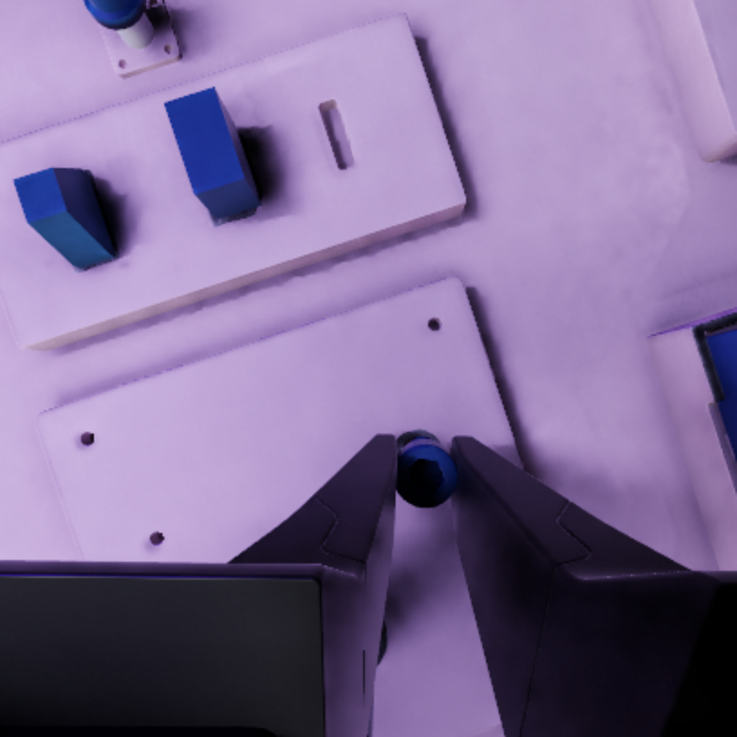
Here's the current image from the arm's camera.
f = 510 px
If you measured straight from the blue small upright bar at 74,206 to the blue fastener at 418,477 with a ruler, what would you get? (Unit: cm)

Approximately 9.6 cm.

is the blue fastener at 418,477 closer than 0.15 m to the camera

yes

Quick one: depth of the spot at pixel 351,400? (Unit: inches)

It's roughly 5.0 in from the lens.

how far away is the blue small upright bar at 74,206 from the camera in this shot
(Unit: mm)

About 120 mm from the camera.

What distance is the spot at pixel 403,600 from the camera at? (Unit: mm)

Roughly 123 mm from the viewpoint.

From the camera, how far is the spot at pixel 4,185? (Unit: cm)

Depth: 13.3 cm.

